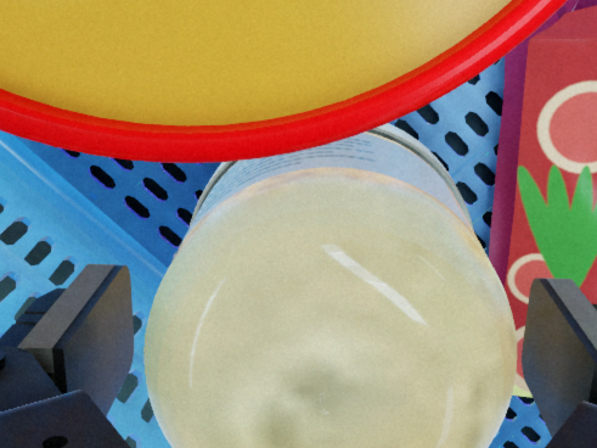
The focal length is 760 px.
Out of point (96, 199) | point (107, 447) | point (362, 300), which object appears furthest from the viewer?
point (96, 199)

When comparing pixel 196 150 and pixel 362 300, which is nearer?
pixel 196 150

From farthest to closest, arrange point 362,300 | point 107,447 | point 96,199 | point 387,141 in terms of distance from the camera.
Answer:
point 96,199 > point 387,141 > point 362,300 > point 107,447

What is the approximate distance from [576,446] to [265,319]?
54 mm

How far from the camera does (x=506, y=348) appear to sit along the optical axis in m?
0.126

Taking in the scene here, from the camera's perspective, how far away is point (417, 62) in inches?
3.45

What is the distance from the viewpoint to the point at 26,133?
8.8 cm

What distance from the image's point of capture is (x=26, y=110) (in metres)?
0.088

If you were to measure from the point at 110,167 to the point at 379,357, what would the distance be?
115mm

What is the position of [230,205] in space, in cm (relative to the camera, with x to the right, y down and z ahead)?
(-1.2, -0.3, 13.2)

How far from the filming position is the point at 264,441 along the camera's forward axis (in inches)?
4.98

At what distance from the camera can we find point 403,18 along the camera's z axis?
0.086 metres

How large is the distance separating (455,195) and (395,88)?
0.094 meters

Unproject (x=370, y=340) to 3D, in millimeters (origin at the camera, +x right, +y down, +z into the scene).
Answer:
(11, 18, 120)

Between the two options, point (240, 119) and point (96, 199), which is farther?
point (96, 199)

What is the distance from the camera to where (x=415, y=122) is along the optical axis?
0.663ft

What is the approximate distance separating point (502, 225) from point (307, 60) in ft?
0.409

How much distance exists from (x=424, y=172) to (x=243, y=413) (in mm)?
62

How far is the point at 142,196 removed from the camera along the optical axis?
0.695 ft

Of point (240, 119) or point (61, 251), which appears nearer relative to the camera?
point (240, 119)

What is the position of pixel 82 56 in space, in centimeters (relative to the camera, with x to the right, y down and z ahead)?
(-2.4, -1.9, 8.9)

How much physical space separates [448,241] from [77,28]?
6.4 cm

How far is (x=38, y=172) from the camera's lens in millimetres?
211
